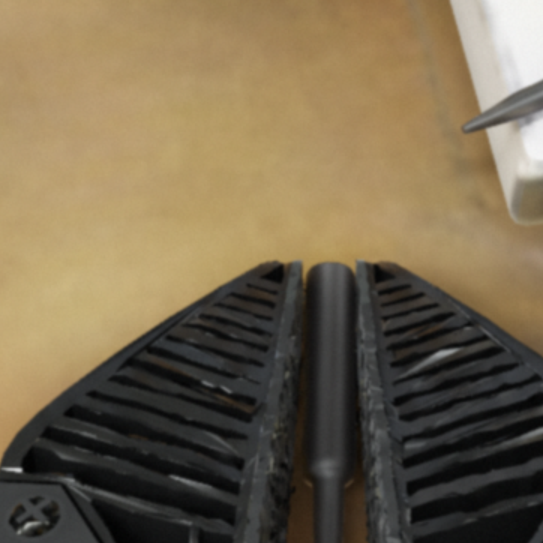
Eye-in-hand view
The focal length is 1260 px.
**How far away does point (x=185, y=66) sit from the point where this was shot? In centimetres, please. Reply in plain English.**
Roughly 19.7 cm.

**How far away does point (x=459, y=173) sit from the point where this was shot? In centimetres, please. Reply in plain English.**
Roughly 18.5 cm.

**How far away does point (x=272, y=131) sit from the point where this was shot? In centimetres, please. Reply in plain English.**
Roughly 19.0 cm.

